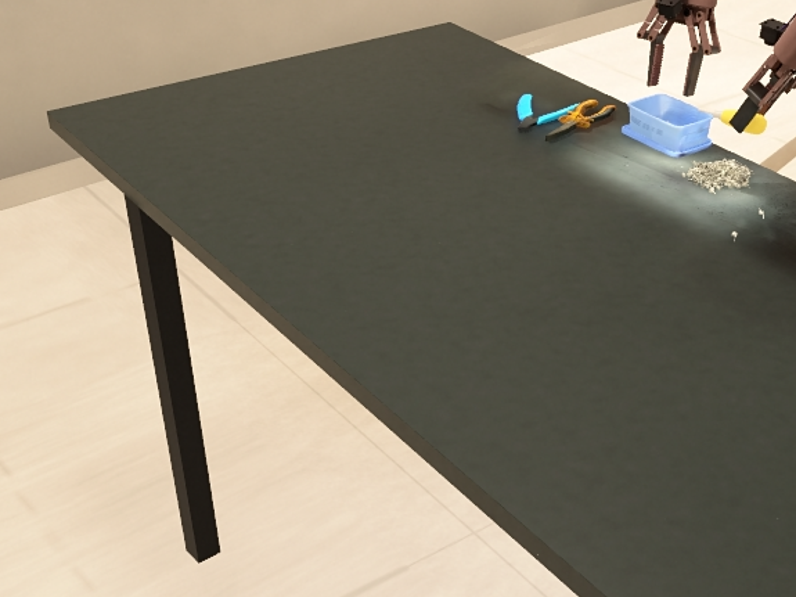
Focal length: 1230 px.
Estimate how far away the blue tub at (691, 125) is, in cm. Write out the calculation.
True size ≈ 12.1 cm
Edge pixels: (627, 103), (707, 138)
Apparent size = √((707 − 627)² + (138 − 103)²) = 87 px
Depth = focal length × true size / apparent size = 1230 × 12.1 / 87 = 171.1 cm
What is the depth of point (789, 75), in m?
1.436
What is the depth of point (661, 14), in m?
1.602
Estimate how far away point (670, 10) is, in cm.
158.8
